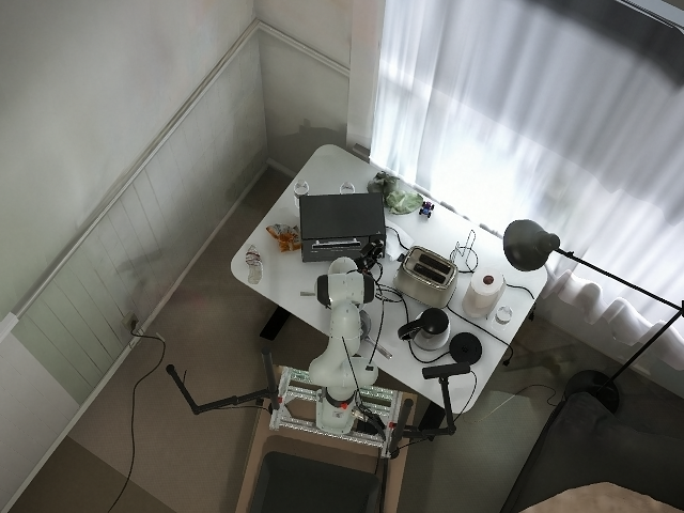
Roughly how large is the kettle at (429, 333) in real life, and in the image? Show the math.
Real size: about 16.7 cm
Edges: (417, 316), (439, 348)
Apparent size = sqrt((439 - 417)^2 + (348 - 316)^2) = 39 px
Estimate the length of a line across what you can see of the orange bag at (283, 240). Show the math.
Real size: about 12.0 cm
Edges: (282, 224), (285, 250)
Apparent size = sqrt((285 - 282)^2 + (250 - 224)^2) = 26 px
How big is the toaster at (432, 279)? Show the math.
Real size: about 24.9 cm
Edges: (400, 264), (454, 290)
Apparent size = sqrt((454 - 400)^2 + (290 - 264)^2) = 60 px
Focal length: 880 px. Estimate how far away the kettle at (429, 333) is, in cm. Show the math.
Depth = focal length * real size / apparent size = 880 * 16.7 / 39 = 376.8 cm
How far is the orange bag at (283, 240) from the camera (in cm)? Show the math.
Depth = focal length * real size / apparent size = 880 * 12.0 / 26 = 406.2 cm
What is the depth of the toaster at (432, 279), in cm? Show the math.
Depth = focal length * real size / apparent size = 880 * 24.9 / 60 = 365.2 cm
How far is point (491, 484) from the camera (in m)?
4.212
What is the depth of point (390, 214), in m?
3.954
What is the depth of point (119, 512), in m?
4.121
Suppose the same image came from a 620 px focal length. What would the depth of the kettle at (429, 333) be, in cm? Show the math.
Depth = focal length * real size / apparent size = 620 * 16.7 / 39 = 265.5 cm
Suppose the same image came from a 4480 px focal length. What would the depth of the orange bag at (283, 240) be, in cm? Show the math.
Depth = focal length * real size / apparent size = 4480 * 12.0 / 26 = 2067.7 cm
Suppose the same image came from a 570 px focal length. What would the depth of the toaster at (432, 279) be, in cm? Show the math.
Depth = focal length * real size / apparent size = 570 * 24.9 / 60 = 236.6 cm
